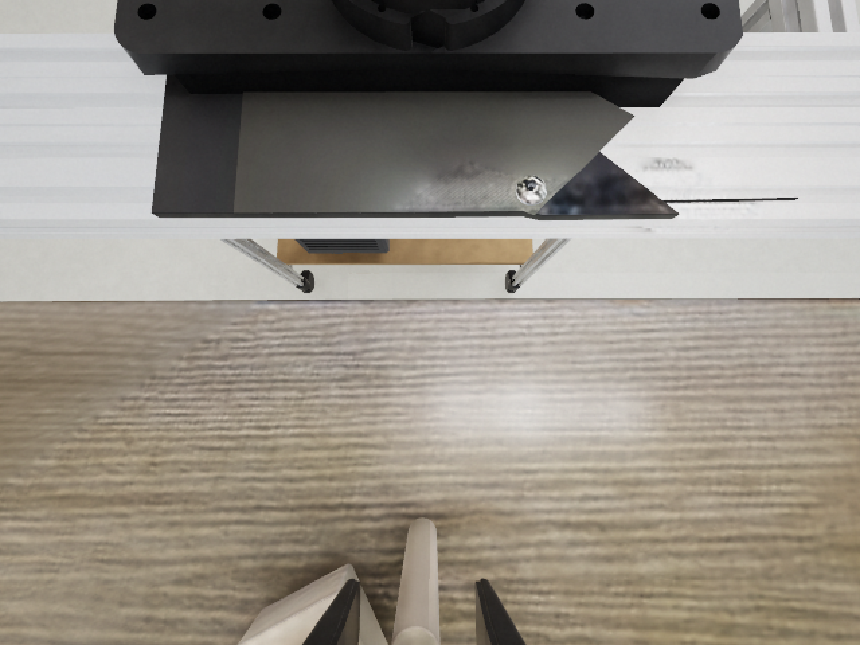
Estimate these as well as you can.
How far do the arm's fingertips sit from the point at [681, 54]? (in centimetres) 17 centimeters.
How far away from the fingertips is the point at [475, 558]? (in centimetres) 4 centimeters.
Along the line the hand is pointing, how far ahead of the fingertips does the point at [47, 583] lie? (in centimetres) 3 centimeters.
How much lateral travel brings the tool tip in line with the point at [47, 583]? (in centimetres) 11 centimeters to the left.
